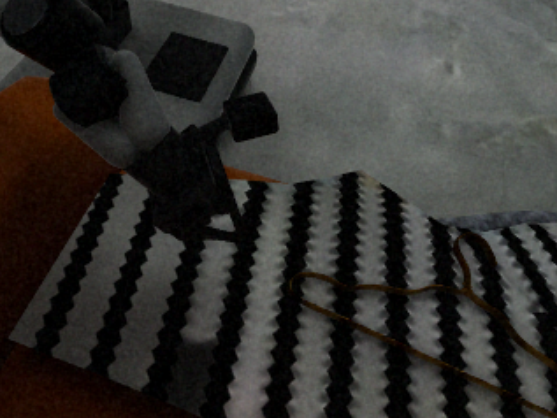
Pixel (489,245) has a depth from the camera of 63.7 cm.
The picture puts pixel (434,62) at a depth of 147.7 cm.
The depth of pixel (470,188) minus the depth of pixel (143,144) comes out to 83.5 cm.
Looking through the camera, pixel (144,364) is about 50.9 cm away.
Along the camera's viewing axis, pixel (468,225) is 68.8 cm out.
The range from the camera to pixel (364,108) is 133.1 cm.
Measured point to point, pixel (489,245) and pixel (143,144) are 47.6 cm apart.
